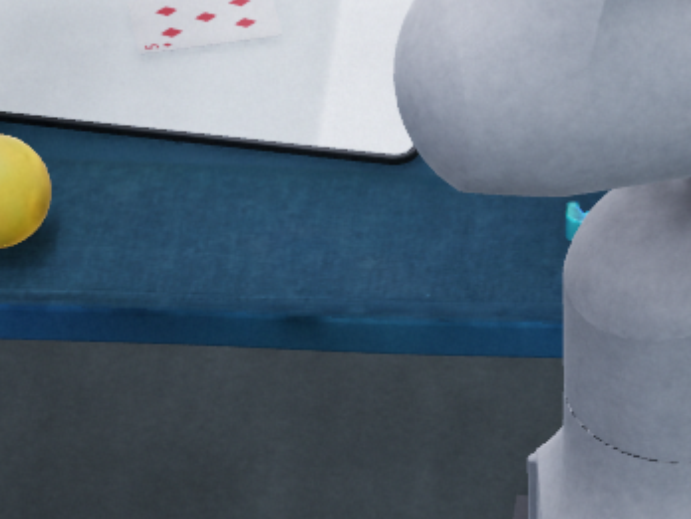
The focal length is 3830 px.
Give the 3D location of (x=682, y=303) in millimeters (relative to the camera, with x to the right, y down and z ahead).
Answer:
(148, 19, 1691)

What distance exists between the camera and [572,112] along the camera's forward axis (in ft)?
5.267

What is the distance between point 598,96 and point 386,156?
0.556 metres

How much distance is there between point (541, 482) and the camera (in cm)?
181.8

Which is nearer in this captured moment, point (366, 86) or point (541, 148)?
point (541, 148)

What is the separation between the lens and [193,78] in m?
2.218

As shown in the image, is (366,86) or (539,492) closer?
(539,492)

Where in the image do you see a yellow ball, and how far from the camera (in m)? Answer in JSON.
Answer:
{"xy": [2, 203], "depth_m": 2.073}

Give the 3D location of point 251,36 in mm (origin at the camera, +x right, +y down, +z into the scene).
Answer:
(-55, -130, 2245)

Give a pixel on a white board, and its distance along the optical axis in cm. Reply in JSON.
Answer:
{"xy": [10, 62], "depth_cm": 223.8}

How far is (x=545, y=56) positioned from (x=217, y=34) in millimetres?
669

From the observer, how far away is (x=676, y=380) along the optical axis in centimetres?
171.2

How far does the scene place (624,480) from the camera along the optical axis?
5.766 feet

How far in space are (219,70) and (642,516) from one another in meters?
0.558

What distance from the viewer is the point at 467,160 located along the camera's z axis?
1619 millimetres

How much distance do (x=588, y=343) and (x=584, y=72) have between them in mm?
172

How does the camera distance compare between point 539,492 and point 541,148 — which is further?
point 539,492

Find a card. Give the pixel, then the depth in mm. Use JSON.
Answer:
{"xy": [153, 24], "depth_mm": 2258}

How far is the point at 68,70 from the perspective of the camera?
7.314 ft

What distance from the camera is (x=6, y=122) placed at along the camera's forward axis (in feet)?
7.218
